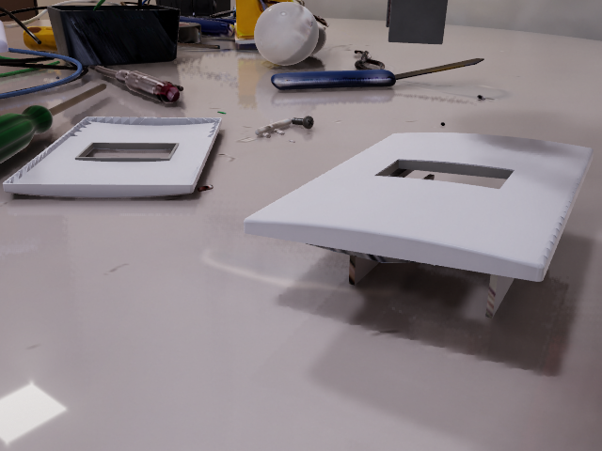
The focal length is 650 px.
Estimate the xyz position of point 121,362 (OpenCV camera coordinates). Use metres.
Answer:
(-0.046, 0.035, 0.167)

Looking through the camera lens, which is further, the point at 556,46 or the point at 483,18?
the point at 483,18

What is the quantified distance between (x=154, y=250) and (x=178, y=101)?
0.251 m

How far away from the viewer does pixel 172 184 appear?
27.3 cm

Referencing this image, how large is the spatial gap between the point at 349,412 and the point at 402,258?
39 millimetres

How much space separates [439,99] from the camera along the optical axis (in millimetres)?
470

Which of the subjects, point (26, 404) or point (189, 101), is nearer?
point (26, 404)

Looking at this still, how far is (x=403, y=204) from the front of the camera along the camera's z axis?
17.9cm

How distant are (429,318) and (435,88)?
1.156 ft

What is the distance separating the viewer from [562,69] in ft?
1.944

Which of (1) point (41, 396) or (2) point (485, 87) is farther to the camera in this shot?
(2) point (485, 87)

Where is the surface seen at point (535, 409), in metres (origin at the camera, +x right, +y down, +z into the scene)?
(0.055, 0.043, 0.150)

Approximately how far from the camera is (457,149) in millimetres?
236

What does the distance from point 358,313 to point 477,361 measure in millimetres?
38

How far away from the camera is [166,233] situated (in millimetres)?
243

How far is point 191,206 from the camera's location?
0.882 ft

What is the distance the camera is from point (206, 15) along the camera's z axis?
999 mm
